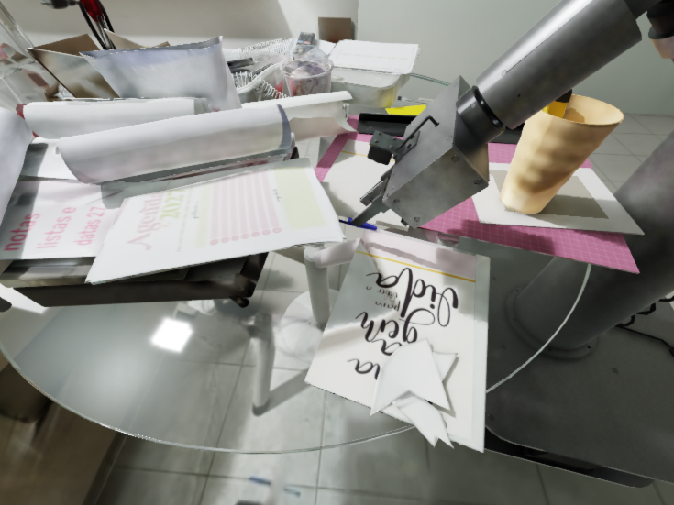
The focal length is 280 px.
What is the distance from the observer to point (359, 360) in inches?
10.62

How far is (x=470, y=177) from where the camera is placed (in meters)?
0.207

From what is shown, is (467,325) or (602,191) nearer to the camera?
(467,325)

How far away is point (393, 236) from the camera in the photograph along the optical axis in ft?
1.237

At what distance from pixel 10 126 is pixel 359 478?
3.314 ft

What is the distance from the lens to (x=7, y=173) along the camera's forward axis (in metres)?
0.309

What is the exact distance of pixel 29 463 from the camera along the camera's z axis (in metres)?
0.580

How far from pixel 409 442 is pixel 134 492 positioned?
779mm

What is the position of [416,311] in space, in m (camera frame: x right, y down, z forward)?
(0.087, 0.064, 0.304)

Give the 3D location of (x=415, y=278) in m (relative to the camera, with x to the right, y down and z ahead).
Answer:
(0.094, 0.030, 0.332)

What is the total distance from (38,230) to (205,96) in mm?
241

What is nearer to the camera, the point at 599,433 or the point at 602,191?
the point at 602,191

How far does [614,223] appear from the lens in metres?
0.386

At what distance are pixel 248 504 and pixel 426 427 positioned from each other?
0.808 meters

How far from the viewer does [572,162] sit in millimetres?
327

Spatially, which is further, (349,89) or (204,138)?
(349,89)

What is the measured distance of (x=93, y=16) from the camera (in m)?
0.604
